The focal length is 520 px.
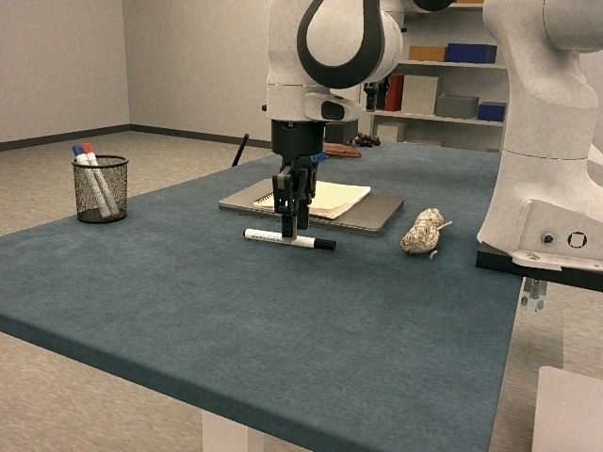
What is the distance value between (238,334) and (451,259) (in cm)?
37.0

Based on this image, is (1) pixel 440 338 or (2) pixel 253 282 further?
(2) pixel 253 282

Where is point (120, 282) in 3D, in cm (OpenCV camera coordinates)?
(-22.6, 7.1, 64.9)

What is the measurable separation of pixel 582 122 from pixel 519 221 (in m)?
0.148

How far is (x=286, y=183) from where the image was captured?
2.282 ft

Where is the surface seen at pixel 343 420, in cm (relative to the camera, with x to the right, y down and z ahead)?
(3.4, 15.8, 42.5)

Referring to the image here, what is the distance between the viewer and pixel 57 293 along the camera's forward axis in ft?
2.021

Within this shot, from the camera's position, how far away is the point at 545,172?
694 mm

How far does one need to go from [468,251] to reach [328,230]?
8.88 inches

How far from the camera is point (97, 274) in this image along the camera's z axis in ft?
2.198

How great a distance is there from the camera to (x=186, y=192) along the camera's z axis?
1.055 meters

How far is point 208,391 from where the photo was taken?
1.508 feet

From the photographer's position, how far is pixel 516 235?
0.713m

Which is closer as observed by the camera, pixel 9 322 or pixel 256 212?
pixel 9 322

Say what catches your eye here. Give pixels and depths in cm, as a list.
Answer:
- brown cloth [337,150]: 146.3 cm
- grey laptop [375,217]: 89.3 cm
- white marker [256,234]: 80.5 cm
- black mesh pen cup [83,217]: 87.4 cm

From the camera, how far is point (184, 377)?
0.472 m

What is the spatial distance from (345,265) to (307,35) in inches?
12.32

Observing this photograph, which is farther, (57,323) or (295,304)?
(295,304)
